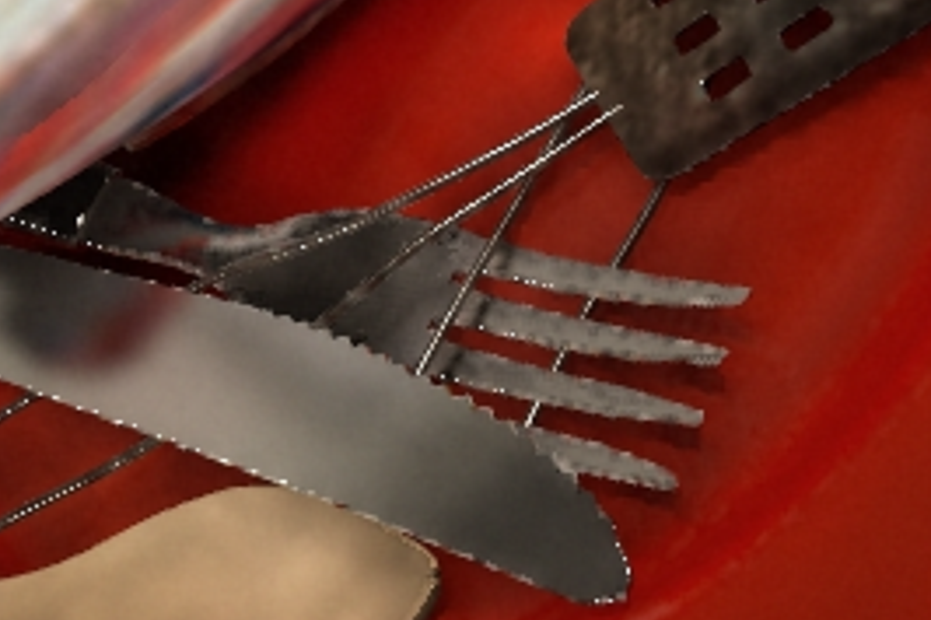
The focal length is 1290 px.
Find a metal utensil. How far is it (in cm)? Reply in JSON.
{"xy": [12, 317], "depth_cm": 16.0}
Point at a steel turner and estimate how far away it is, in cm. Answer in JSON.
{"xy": [656, 103], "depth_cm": 14.5}
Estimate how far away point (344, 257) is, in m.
0.156
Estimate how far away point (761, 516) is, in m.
0.118
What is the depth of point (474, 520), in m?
0.128
